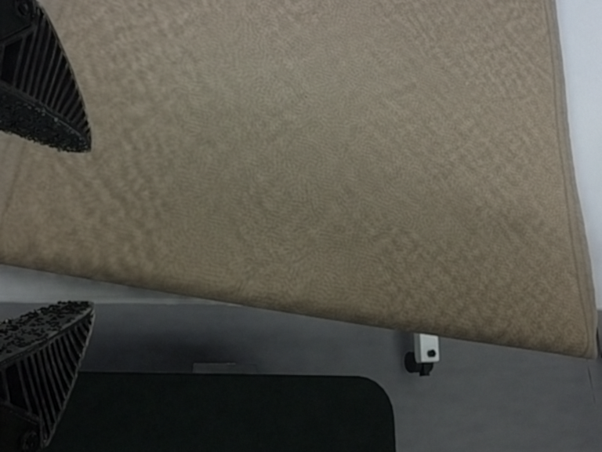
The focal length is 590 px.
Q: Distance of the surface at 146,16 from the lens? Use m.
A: Approximately 0.296 meters.
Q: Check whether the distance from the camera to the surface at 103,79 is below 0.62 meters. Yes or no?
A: Yes.
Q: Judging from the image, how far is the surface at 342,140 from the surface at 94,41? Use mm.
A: Best guess: 133 millimeters.
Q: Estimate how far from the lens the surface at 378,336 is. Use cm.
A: The camera is 120.9 centimeters from the surface at 378,336.
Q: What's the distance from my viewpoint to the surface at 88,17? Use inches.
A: 11.1 inches, roughly.
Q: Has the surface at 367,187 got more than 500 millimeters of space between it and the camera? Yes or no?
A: No.
